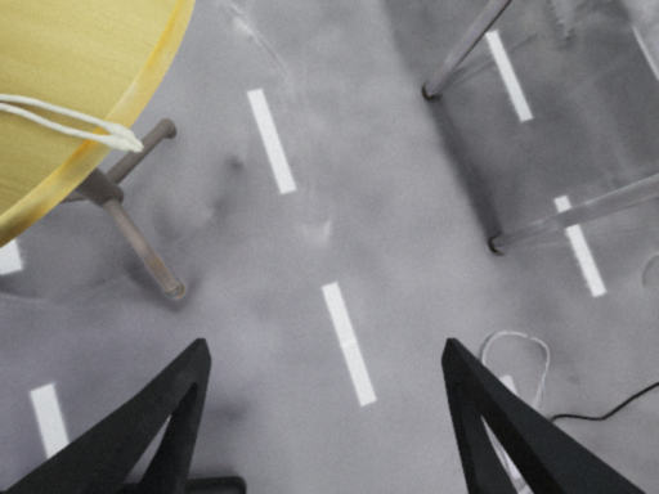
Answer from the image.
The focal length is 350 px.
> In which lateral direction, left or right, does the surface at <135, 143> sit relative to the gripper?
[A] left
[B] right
[A] left
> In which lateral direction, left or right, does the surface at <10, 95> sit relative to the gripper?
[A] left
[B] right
[A] left
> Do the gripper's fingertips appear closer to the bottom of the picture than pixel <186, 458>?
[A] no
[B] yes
[A] no
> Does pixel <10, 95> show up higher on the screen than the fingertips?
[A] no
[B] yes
[B] yes
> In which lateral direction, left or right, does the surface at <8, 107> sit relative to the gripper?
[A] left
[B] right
[A] left
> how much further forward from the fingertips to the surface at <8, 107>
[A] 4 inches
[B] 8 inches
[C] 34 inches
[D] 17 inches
[A] 4 inches
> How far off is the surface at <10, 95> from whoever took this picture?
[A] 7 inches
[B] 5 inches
[A] 7 inches
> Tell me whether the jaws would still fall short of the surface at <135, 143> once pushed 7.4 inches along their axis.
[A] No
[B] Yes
[A] No
